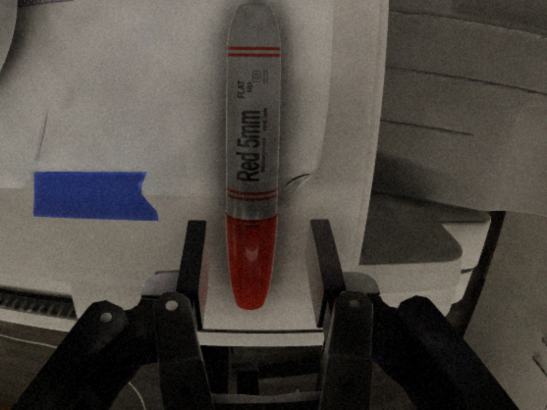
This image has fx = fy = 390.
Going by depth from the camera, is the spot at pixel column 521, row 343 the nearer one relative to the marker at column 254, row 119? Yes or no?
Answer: no
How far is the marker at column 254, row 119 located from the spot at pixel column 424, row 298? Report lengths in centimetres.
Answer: ~9 centimetres
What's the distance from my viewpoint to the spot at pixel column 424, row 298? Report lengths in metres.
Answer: ~0.11 metres
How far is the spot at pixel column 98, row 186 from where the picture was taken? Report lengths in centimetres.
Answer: ~17 centimetres
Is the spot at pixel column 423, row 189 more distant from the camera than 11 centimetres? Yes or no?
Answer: yes
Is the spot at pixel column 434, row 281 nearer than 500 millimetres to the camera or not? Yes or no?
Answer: yes
